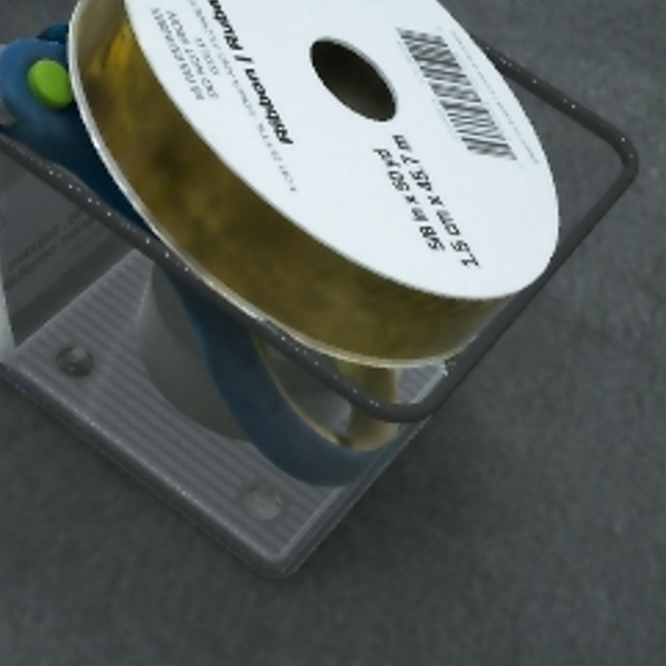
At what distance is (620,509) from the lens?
36.9 cm

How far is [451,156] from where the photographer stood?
30.0 centimetres

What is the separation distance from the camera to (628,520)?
0.367m

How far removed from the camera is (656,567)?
0.361m

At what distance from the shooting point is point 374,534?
0.346 m

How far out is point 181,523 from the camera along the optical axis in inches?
13.09

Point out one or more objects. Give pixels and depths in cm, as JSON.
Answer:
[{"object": "clear case", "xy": [70, 297], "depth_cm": 29.8}, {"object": "ribbon spool", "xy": [286, 125], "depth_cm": 27.1}]

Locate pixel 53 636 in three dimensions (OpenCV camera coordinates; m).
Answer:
(-0.054, 0.059, 0.305)

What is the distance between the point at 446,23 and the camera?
332mm

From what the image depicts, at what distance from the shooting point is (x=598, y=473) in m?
0.374

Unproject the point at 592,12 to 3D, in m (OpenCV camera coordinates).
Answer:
(0.078, -0.097, 0.494)
